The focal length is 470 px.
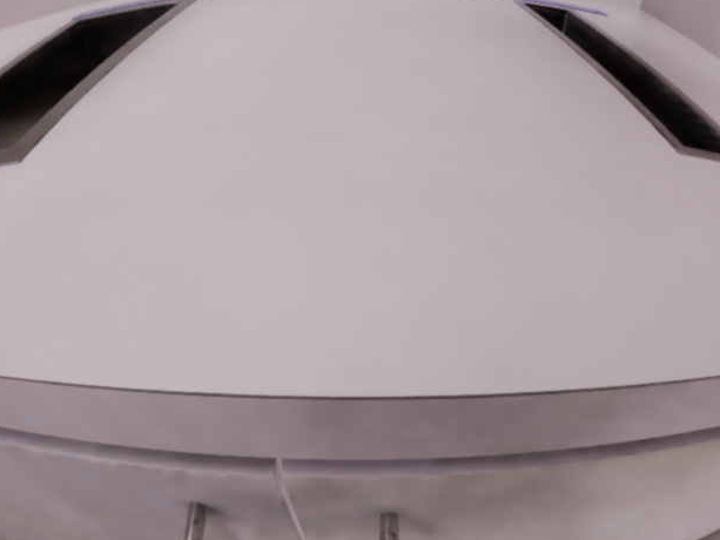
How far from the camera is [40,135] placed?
20.1cm

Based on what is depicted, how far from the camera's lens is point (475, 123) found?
19.9 cm

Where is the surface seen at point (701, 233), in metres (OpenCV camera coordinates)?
(0.135, -0.016, 0.151)

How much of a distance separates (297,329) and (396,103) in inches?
5.37

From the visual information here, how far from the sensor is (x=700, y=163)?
0.629 ft

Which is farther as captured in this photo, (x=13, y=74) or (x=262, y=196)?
(x=13, y=74)

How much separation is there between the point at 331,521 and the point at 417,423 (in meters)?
0.097

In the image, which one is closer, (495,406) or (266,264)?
(495,406)

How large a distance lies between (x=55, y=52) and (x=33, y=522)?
0.444 metres

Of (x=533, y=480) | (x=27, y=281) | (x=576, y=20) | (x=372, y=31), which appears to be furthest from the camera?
(x=576, y=20)

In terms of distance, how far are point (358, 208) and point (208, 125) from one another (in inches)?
3.65

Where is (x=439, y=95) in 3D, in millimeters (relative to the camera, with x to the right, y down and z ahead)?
(40, -87, 220)

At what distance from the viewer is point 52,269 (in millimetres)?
131

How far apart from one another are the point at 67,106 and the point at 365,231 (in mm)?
209

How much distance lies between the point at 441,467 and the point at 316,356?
6.4cm

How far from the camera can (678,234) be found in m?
0.149

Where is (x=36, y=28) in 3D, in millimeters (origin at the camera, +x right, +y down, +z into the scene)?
(-398, -309, 435)

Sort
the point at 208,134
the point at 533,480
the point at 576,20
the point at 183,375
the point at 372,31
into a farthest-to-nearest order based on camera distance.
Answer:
1. the point at 576,20
2. the point at 372,31
3. the point at 208,134
4. the point at 533,480
5. the point at 183,375

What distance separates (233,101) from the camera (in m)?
0.214

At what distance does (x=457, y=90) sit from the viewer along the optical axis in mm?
225

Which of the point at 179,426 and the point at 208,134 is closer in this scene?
the point at 179,426

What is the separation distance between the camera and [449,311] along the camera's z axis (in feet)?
0.398

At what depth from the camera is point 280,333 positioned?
0.115 m
